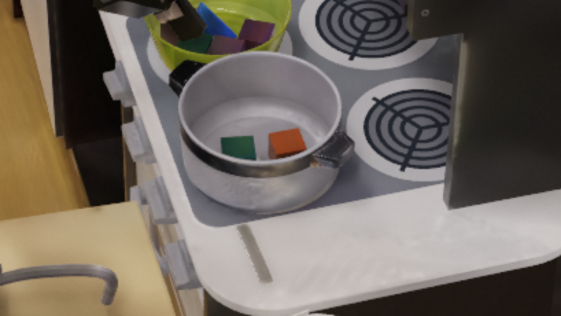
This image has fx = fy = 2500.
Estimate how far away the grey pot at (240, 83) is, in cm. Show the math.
True size ≈ 12.4 cm
Opposite edges: (181, 145), (342, 114)
Size in the image = √((342 - 181)² + (145 - 114)²) = 164 px
Distance = focal length · true size / size in the image = 2500 · 12.4 / 164 = 189.0 cm
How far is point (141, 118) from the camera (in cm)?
203.1
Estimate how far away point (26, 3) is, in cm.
267.1
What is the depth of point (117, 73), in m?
2.095
